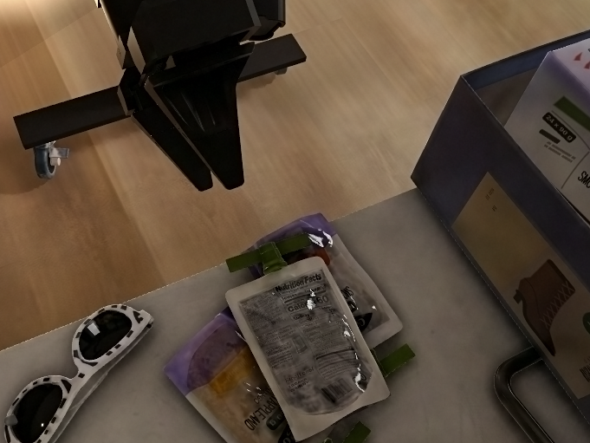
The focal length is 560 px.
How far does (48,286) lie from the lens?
0.993 m

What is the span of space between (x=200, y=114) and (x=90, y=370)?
181 millimetres

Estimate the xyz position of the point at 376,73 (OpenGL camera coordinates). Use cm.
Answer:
(18.9, 35.1, -135.7)

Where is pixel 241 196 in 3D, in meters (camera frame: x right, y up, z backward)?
(-0.113, 0.051, -1.144)

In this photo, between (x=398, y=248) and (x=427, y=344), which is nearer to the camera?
(x=427, y=344)

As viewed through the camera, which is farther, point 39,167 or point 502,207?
point 39,167

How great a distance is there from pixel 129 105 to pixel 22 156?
84.2 cm

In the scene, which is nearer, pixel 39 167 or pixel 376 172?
pixel 39 167

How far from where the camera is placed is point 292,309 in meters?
0.382

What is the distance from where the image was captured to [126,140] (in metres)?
1.169

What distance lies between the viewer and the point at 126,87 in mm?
395

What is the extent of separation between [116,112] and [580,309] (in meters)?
0.934

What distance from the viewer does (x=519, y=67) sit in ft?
1.408

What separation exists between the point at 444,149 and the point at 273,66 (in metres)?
0.816

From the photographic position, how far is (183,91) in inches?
11.62

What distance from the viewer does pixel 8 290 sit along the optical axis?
97.8 centimetres

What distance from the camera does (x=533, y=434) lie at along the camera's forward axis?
386 mm

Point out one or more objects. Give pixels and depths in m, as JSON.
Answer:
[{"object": "food pouch", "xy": [297, 299], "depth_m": 0.387}, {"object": "white sunglasses", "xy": [96, 356], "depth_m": 0.357}]
